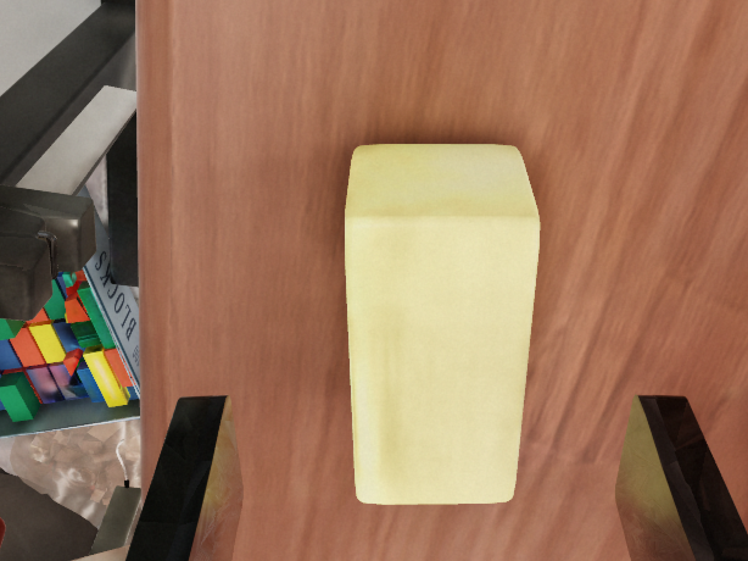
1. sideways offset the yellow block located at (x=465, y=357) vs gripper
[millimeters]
6 right
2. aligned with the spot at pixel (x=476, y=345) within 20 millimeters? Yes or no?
yes
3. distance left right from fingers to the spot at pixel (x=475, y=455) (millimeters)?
9 right
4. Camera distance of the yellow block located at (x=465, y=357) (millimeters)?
135
